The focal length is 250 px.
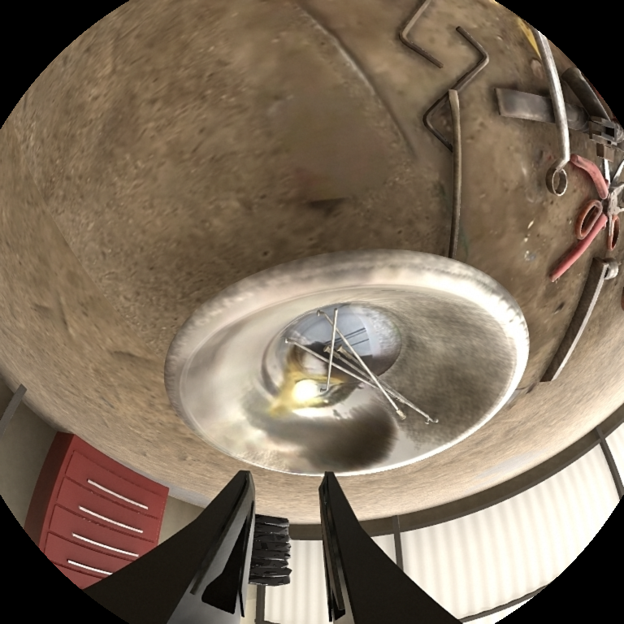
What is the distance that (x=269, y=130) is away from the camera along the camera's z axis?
0.145m

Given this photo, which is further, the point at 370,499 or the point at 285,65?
the point at 370,499

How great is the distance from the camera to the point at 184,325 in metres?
0.127

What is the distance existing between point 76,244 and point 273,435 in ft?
1.112

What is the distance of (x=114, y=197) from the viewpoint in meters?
0.166

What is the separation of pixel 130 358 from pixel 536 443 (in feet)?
5.105

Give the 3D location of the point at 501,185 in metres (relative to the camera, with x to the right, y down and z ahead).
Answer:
(0.170, -0.113, 0.157)

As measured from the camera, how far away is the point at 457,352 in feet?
0.686

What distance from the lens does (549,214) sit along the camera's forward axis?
0.539ft

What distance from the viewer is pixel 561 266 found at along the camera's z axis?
190 mm

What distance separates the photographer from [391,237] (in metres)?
0.196

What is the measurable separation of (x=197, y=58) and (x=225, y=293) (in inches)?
7.35

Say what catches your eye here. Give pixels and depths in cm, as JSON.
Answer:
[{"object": "allen key", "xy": [466, 75], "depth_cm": 10.0}, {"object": "red handled pliers", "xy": [577, 250], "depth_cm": 17.4}, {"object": "ring spanner", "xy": [548, 184], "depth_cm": 13.2}]

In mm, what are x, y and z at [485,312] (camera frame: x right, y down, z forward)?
(104, 0, 124)

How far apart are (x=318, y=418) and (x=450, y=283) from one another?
259 mm

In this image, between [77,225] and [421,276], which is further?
[77,225]

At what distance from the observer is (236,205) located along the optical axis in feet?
0.596

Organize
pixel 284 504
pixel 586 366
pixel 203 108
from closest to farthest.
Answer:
pixel 203 108, pixel 586 366, pixel 284 504
